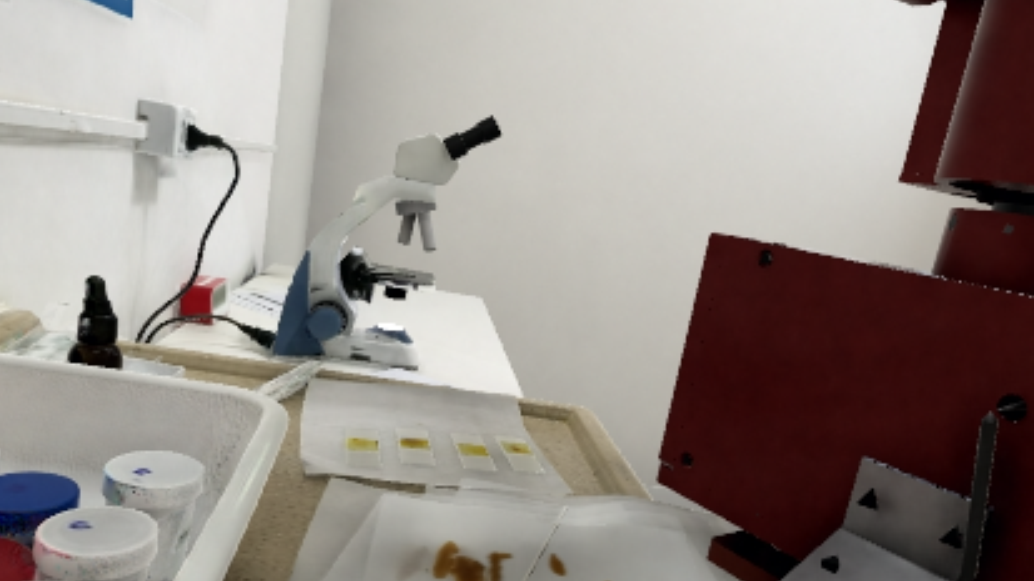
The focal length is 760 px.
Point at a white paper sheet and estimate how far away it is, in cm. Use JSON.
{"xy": [454, 404], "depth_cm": 69.9}
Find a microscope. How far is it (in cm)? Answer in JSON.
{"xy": [309, 331], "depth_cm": 109.2}
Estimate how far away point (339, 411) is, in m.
0.642
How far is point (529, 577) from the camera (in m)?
0.424
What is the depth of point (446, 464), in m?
0.572
